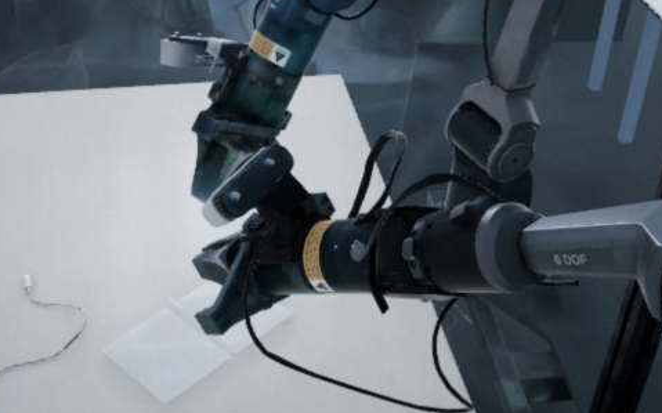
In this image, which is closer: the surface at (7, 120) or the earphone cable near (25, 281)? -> The earphone cable near (25, 281) is nearer.
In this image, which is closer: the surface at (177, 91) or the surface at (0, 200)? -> The surface at (0, 200) is nearer.
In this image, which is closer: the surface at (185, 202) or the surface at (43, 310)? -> The surface at (43, 310) is nearer.
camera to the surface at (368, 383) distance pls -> Depth: 965 millimeters.
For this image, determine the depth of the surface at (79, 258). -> Roughly 1104 millimeters.
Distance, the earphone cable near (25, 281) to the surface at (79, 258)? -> 69 millimeters or so.
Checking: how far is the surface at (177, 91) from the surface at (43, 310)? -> About 483 millimeters.
